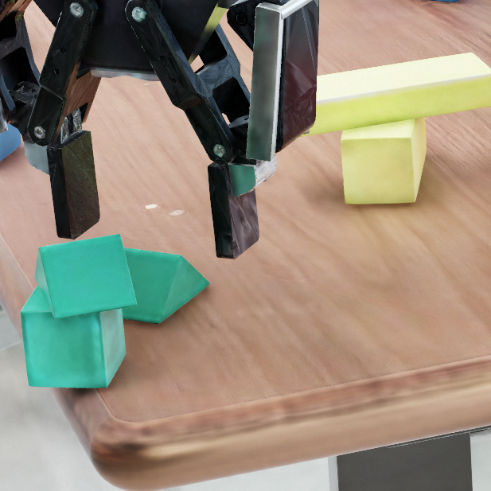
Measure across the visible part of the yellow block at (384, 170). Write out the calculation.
Real span ≈ 3.2 cm
Edge pixels: (382, 124), (387, 203)
Span in pixels = √((387 − 382)² + (203 − 124)²) = 79 px
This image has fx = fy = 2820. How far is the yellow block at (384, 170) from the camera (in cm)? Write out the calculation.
Depth = focal length × real span / span in pixels = 2820 × 3.2 / 79 = 114.2 cm
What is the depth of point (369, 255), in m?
1.085
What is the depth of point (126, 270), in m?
0.989
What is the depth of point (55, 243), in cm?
112.9
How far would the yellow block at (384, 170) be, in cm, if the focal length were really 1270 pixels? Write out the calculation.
Depth = focal length × real span / span in pixels = 1270 × 3.2 / 79 = 51.4 cm
